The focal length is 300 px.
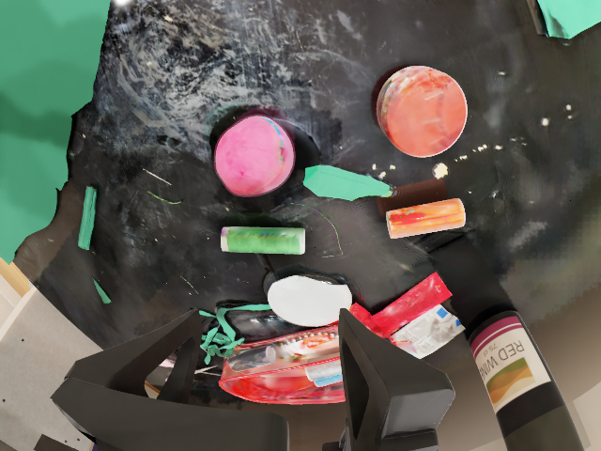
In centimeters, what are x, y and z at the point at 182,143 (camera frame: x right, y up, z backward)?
(-7.4, 5.1, -17.5)

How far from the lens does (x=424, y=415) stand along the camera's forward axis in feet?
0.23

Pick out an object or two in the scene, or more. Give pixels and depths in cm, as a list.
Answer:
- orange thread spool (449, 214): 17.4 cm
- dark wine bottle (532, 384): 18.7 cm
- white round disc (317, 308): 24.3 cm
- green thread spool (241, 235): 19.5 cm
- green fabric scrap (334, 184): 18.8 cm

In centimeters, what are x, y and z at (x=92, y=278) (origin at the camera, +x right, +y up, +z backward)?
(-20.1, -5.1, -24.1)

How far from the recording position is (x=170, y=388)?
115 millimetres

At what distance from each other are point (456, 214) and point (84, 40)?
0.26m

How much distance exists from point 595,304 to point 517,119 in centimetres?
36.4

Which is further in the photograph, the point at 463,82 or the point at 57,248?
the point at 57,248

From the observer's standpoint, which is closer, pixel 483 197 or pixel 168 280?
pixel 483 197

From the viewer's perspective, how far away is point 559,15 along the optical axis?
11.0 cm

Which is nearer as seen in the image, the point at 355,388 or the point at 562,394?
the point at 355,388

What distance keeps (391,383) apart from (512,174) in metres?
0.19

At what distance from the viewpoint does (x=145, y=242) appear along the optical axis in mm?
217

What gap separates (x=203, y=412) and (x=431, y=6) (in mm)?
207

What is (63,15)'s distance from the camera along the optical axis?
0.11m

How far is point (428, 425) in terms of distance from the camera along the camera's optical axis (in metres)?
0.07

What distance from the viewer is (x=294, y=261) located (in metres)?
0.23

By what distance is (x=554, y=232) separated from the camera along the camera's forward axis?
0.21 meters
